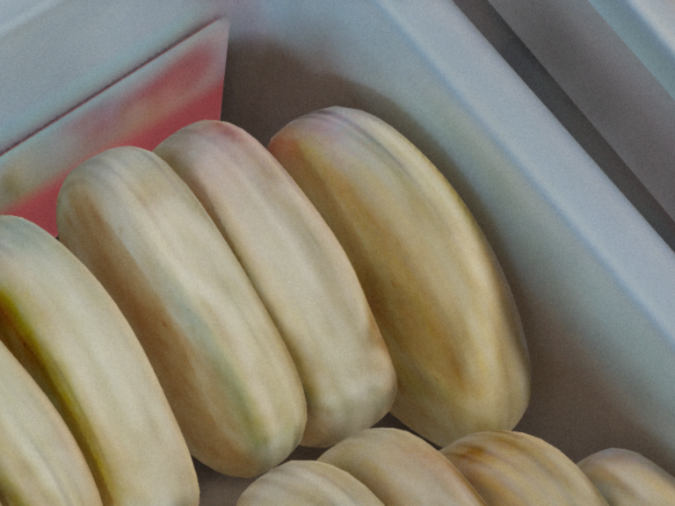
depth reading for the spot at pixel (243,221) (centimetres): 89
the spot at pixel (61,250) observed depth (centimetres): 88
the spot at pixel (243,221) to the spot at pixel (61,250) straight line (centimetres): 5
